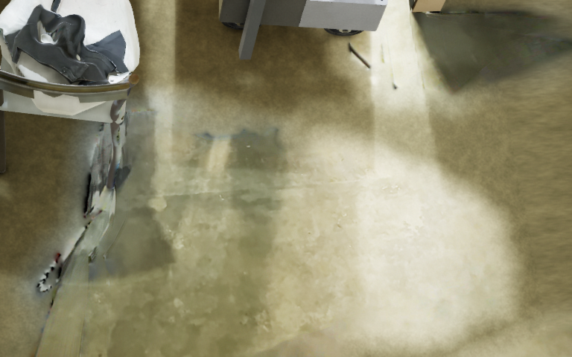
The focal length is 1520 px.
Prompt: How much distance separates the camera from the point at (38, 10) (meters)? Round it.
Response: It's about 4.6 meters away.

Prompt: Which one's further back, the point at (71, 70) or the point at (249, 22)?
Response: The point at (249, 22) is the more distant one.

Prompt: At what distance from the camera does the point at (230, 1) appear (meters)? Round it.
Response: It's roughly 5.2 meters from the lens.

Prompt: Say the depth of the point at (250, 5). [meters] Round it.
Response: Around 5.2 meters.

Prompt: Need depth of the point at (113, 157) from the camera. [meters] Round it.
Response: It's about 5.0 meters away.

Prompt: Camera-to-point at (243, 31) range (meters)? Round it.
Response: It's roughly 5.4 meters from the lens.

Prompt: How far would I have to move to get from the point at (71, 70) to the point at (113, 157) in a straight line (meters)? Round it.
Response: 0.6 meters

